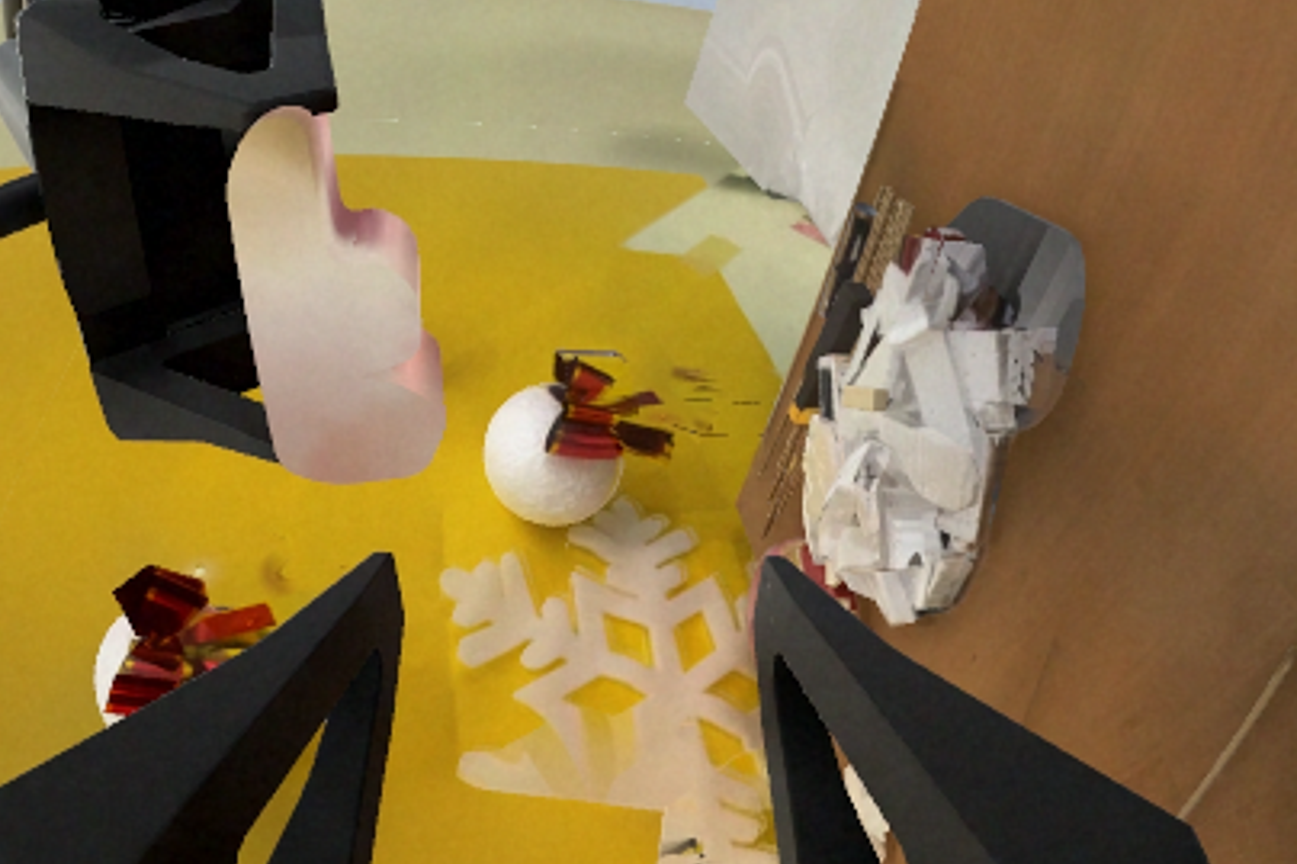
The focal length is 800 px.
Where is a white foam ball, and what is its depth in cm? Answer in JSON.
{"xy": [544, 448], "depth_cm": 51.7}
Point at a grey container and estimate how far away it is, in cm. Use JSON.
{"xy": [1025, 277], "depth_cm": 28.4}
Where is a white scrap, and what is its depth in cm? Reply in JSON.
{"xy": [884, 361], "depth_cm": 34.7}
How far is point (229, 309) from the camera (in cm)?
18.5
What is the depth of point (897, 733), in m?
0.065
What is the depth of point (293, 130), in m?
0.096
